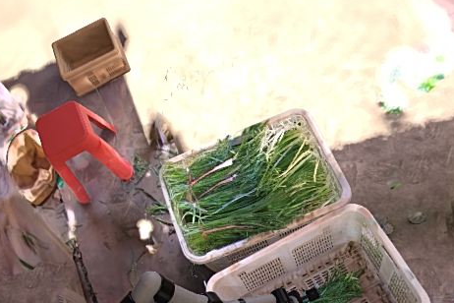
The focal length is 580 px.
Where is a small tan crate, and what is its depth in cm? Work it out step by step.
Pixel: (108, 59)
Edge pixels: (76, 30), (103, 84)
Span in pixels = √((103 − 76)² + (84 − 30)²) = 60 px
Real span ≈ 33.3 cm
Distance from the camera = focal length × real span ÷ span in pixels = 580 × 33.3 ÷ 60 = 321.9 cm
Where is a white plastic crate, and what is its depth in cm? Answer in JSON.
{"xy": [221, 262], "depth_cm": 237.0}
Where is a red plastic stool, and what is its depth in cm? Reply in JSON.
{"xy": [72, 125], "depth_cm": 264.2}
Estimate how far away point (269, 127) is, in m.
2.44
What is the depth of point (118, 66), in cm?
317.8
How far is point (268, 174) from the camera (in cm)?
226.1
